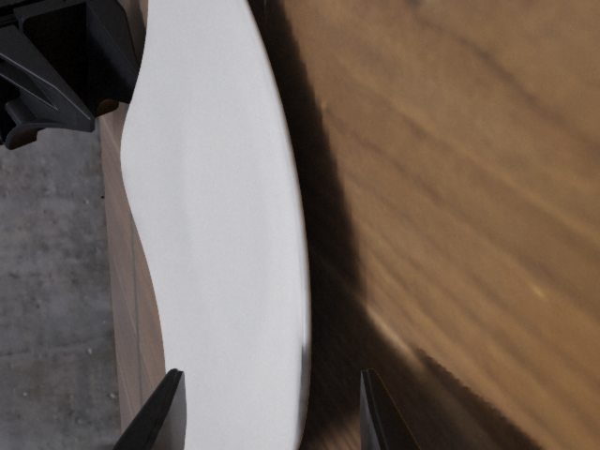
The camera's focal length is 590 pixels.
[request] What is the distance between the camera and the surface at column 397, row 133?
1. 0.26 metres
2. 0.13 metres
3. 0.52 metres
4. 0.06 metres
[reply] 2
[request] What is the distance between the camera and the surface at column 207, row 277?
1. 0.49 metres
2. 0.28 metres
3. 0.16 metres
[reply] 2
[request] What is the distance between the camera and the surface at column 107, row 388?
1. 1.41 metres
2. 0.55 metres
3. 0.35 metres
4. 0.88 metres
[reply] 4
[request] What is the distance between the camera and the surface at column 416, row 52?
1. 0.06 metres
2. 0.12 metres
[reply] 2
[request] What is the distance between the camera and the surface at column 429, row 250?
1. 0.04 metres
2. 0.12 metres
3. 0.07 metres
4. 0.22 metres
[reply] 2
[request] What is the distance between the camera and the surface at column 61, row 167?
1. 0.72 metres
2. 1.12 metres
[reply] 1
